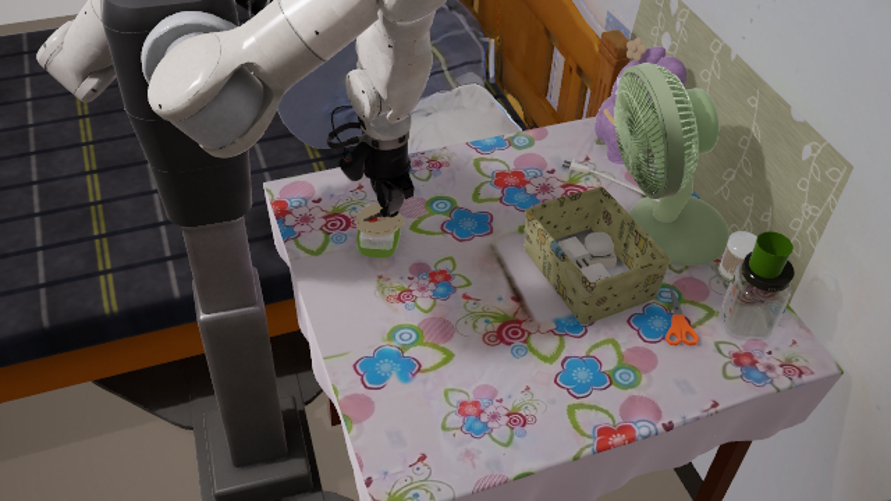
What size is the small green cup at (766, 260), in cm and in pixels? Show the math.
Real size ≈ 7.2 cm
Opposite edges: (759, 275), (779, 234)
Size in pixels = sqrt((779 - 759)^2 + (275 - 234)^2) = 46 px
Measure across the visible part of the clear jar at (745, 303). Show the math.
Real size ≈ 9.1 cm
Opposite edges: (725, 294), (779, 318)
Size in pixels = sqrt((779 - 725)^2 + (318 - 294)^2) = 59 px
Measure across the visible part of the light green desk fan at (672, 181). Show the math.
Real size ≈ 34.9 cm
Opposite edges: (661, 66), (680, 265)
Size in pixels = sqrt((680 - 661)^2 + (265 - 66)^2) = 200 px
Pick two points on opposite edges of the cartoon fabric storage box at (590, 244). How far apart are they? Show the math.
Real size ≈ 23.0 cm
Opposite edges: (555, 199), (637, 306)
Size in pixels = sqrt((637 - 555)^2 + (306 - 199)^2) = 135 px
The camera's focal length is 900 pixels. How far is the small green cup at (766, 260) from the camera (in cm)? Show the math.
Distance from the camera = focal length * real size / size in pixels = 900 * 7.2 / 46 = 140.9 cm
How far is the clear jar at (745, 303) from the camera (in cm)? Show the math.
Distance from the camera = focal length * real size / size in pixels = 900 * 9.1 / 59 = 138.8 cm
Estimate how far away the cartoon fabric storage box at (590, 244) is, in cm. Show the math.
Distance from the camera = focal length * real size / size in pixels = 900 * 23.0 / 135 = 153.3 cm
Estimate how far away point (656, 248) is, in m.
1.482
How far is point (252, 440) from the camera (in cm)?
187.1
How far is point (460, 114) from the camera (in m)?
2.157
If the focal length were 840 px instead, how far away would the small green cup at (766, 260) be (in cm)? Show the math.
Distance from the camera = focal length * real size / size in pixels = 840 * 7.2 / 46 = 131.5 cm
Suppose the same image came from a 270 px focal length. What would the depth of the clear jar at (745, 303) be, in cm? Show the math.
Distance from the camera = focal length * real size / size in pixels = 270 * 9.1 / 59 = 41.6 cm
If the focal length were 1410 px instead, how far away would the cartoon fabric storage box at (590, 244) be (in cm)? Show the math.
Distance from the camera = focal length * real size / size in pixels = 1410 * 23.0 / 135 = 240.2 cm
